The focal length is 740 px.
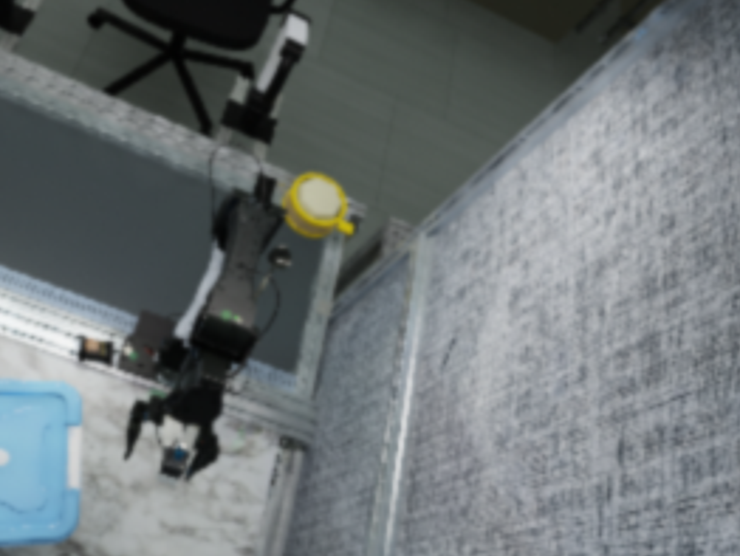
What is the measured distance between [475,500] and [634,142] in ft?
1.495

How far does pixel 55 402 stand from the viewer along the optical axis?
3.581 ft

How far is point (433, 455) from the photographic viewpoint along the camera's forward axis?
103.9cm

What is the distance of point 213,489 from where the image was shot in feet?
4.366

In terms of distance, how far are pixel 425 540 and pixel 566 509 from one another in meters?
0.268

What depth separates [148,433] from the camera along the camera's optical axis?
1.315 m

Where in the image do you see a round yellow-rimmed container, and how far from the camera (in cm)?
[312,210], 161.8 cm

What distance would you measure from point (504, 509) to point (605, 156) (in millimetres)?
434

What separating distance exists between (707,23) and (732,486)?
50.9 cm

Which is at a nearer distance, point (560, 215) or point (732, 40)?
point (732, 40)

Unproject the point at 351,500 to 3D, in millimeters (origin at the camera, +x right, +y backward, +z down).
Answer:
(-36, -1223, 366)

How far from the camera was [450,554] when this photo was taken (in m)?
0.913

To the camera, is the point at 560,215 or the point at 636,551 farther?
the point at 560,215

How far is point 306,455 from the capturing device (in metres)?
1.471

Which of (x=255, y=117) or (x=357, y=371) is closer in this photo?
(x=357, y=371)

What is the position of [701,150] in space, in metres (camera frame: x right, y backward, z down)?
(0.322, -0.792, -0.126)

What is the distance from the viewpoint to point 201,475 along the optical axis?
1.331 metres

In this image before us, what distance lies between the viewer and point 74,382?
4.223ft
